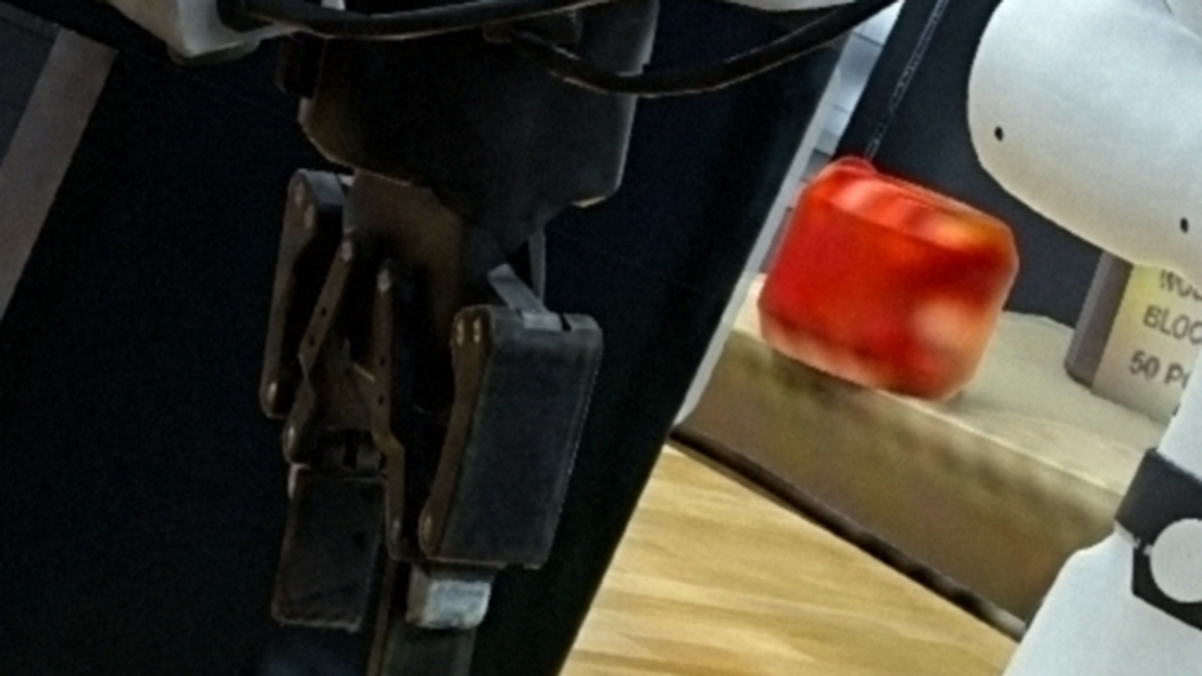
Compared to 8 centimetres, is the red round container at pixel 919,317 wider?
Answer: yes
